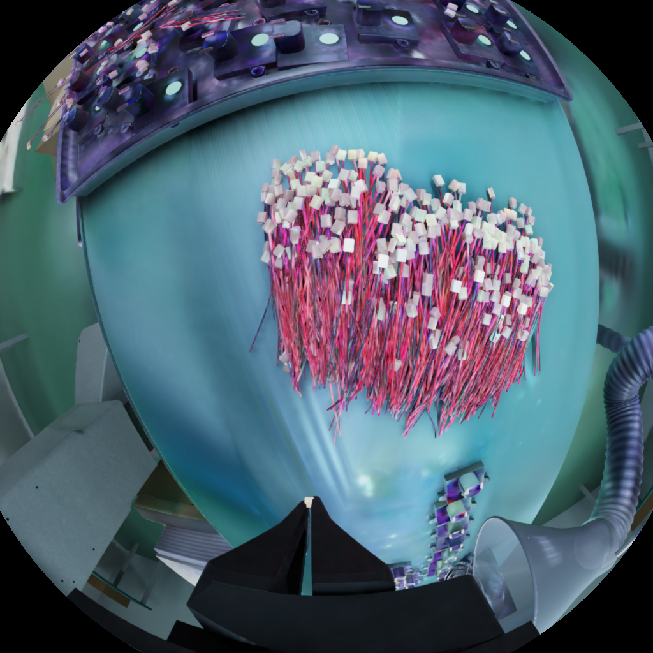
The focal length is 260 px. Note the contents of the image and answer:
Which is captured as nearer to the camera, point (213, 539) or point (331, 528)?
point (331, 528)

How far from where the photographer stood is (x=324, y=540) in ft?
0.198

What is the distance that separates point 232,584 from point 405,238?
0.136 m

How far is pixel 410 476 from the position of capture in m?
0.169

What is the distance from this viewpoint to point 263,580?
0.039 m

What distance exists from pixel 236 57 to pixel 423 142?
11.7cm

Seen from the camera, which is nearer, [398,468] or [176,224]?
[176,224]

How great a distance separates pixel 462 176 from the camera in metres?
0.114

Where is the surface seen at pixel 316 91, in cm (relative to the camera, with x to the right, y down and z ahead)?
(-0.6, -13.1, 10.2)

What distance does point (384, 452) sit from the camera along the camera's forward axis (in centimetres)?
16.2

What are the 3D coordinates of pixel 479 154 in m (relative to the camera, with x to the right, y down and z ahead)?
(0.090, -0.101, 0.109)

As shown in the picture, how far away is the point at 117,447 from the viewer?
0.322 metres

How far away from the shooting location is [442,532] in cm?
18.5

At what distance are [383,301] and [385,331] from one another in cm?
1.6

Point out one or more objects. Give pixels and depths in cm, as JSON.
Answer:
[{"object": "purple module", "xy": [455, 481], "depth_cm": 16.2}]

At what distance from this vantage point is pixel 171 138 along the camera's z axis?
0.107 m

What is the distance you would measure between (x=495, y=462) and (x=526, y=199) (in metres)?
0.206

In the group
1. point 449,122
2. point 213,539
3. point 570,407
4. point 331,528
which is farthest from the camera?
point 213,539
